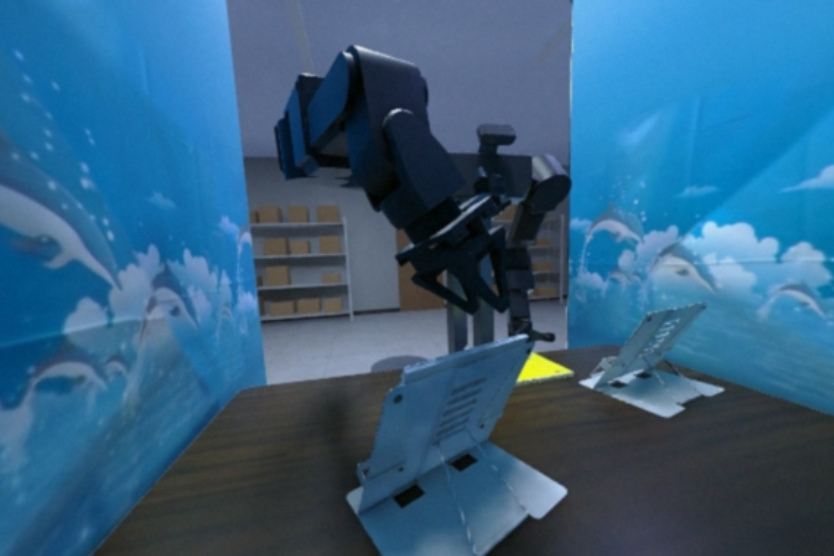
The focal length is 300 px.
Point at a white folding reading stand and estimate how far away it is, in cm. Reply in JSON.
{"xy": [669, 396], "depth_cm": 55.2}
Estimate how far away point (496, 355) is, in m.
0.313
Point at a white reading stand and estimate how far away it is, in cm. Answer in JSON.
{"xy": [472, 505], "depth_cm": 33.0}
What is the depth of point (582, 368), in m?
0.705
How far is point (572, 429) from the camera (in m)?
0.468
